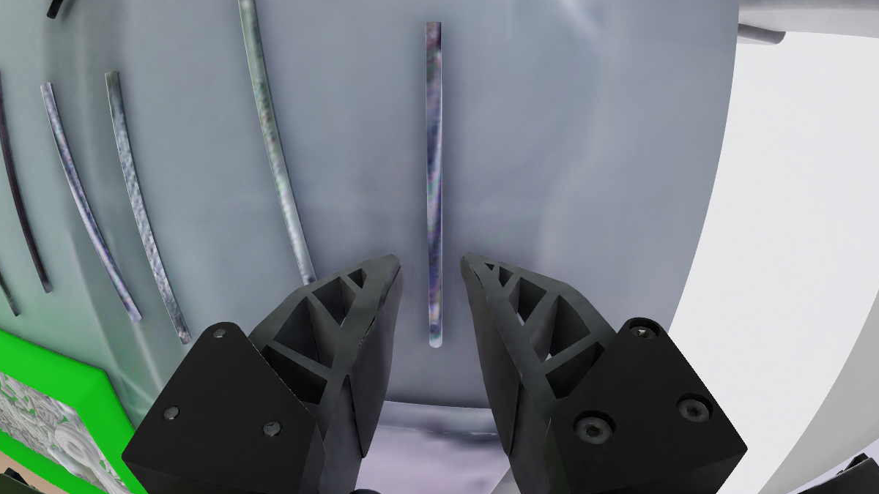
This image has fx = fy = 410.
Input: For alignment with the rod at (436, 284), how much vertical motion in the tool frame does the gripper need? Report lengths in millimetres.
Output: down 12
Input: You're trying to reach the surface at (99, 236). Move left or right?
Output: left
Input: How would you describe where the surface at (438, 244) is, relative to the fingers, on all three gripper axes? Report lengths in millimetres.
Output: right 2, up 3 and forward 10
